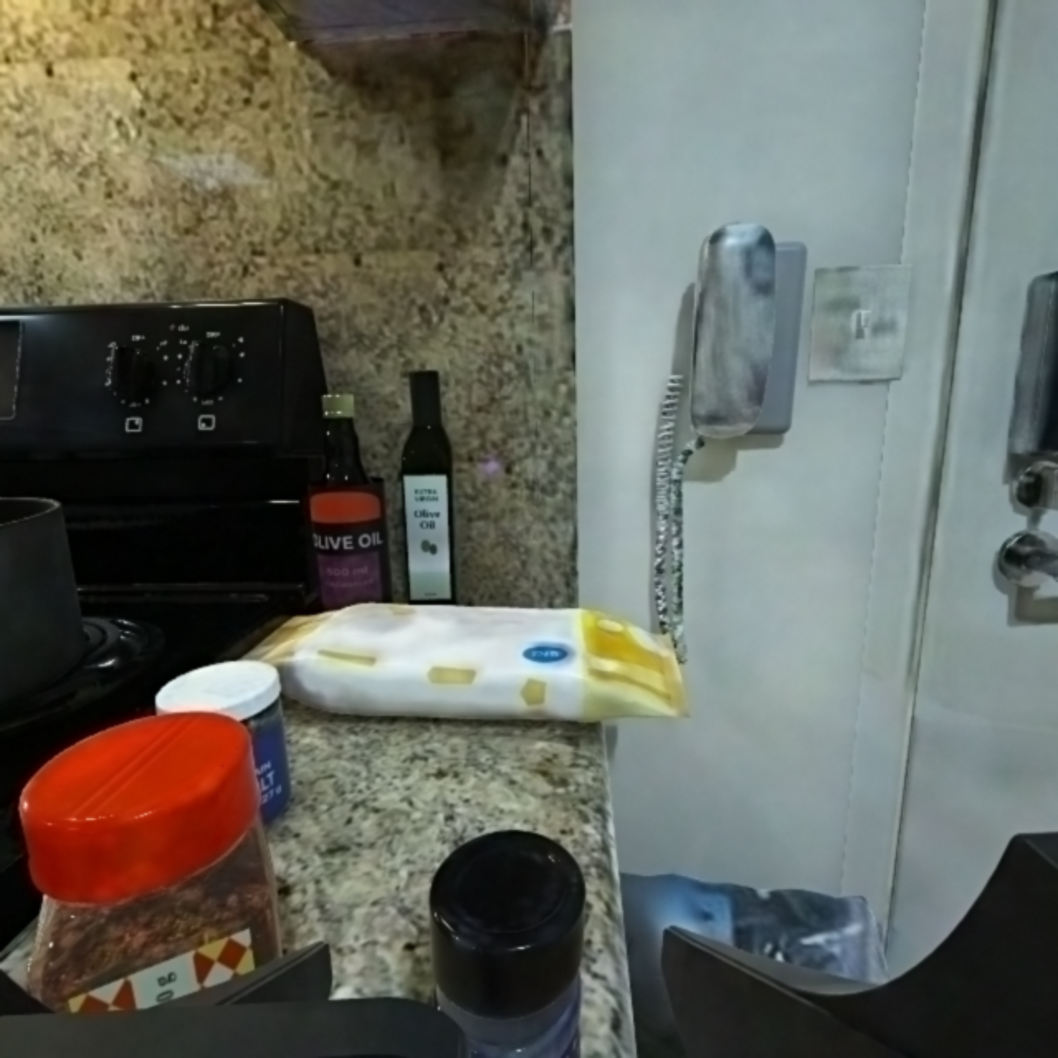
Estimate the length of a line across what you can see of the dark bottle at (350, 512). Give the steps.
Real span ≈ 7.1 cm
Edges: (310, 517), (386, 509)
Apparent span = √((386 − 310)² + (517 − 509)²) = 76 px
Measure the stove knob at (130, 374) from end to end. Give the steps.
Real span ≈ 4.9 cm
Edges: (126, 399), (135, 348)
Apparent span = √((135 − 126)² + (399 − 348)²) = 52 px
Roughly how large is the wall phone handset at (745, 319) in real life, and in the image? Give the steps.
Real span ≈ 19.4 cm
Edges: (735, 436), (755, 223)
Apparent span = √((755 − 735)² + (436 − 223)²) = 214 px
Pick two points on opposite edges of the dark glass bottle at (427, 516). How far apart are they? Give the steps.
Real span ≈ 5.2 cm
Edges: (403, 517), (456, 515)
Apparent span = √((456 − 403)² + (517 − 515)²) = 53 px
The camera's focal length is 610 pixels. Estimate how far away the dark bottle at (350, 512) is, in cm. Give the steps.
Depth = focal length × real span ÷ apparent span = 610 × 7.1 ÷ 76 = 57.0 cm
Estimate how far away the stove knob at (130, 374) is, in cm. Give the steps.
Depth = focal length × real span ÷ apparent span = 610 × 4.9 ÷ 52 = 57.5 cm
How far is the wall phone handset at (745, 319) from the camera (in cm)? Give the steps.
Depth = focal length × real span ÷ apparent span = 610 × 19.4 ÷ 214 = 55.3 cm
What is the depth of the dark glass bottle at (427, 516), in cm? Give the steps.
Depth = focal length × real span ÷ apparent span = 610 × 5.2 ÷ 53 = 59.8 cm
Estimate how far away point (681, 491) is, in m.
0.657
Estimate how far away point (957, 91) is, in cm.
57.7
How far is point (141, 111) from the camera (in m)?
0.619
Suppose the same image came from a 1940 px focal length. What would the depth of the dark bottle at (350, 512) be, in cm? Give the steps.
Depth = focal length × real span ÷ apparent span = 1940 × 7.1 ÷ 76 = 181.2 cm
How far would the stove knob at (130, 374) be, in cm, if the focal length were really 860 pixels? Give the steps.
Depth = focal length × real span ÷ apparent span = 860 × 4.9 ÷ 52 = 81.0 cm
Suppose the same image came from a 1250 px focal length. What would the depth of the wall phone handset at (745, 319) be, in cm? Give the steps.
Depth = focal length × real span ÷ apparent span = 1250 × 19.4 ÷ 214 = 113.3 cm
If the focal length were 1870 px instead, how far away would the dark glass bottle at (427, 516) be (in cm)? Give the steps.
Depth = focal length × real span ÷ apparent span = 1870 × 5.2 ÷ 53 = 183.5 cm
